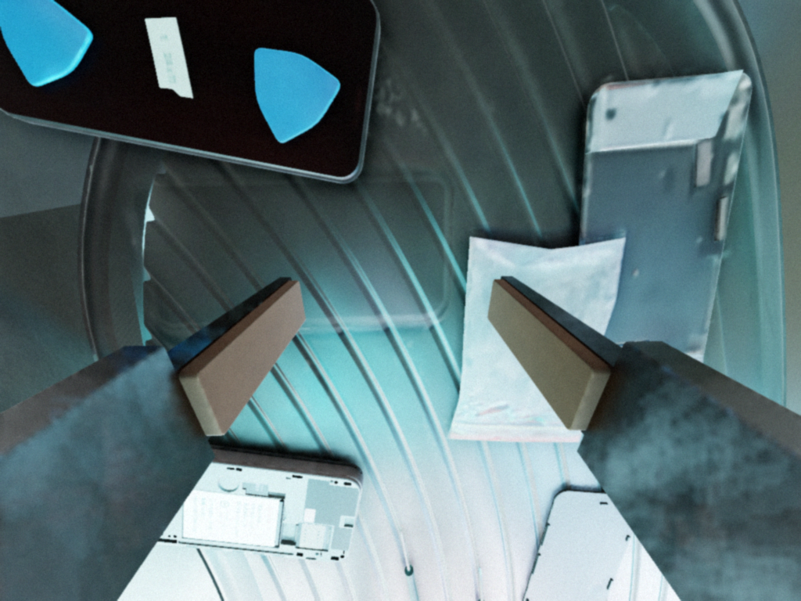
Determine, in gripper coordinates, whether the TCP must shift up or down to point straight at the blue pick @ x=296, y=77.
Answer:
up
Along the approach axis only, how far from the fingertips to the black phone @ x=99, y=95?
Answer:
roughly 0.040 meters
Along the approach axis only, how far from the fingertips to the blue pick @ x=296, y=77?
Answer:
roughly 0.040 meters
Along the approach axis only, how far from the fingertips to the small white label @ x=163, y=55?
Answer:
roughly 0.041 meters
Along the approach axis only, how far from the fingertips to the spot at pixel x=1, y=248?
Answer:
roughly 0.036 meters
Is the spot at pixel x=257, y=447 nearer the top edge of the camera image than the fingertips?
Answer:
no
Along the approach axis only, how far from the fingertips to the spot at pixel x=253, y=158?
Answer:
roughly 0.036 meters
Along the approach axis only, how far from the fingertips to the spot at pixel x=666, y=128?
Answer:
roughly 0.043 meters
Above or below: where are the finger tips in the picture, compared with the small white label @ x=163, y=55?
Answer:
below
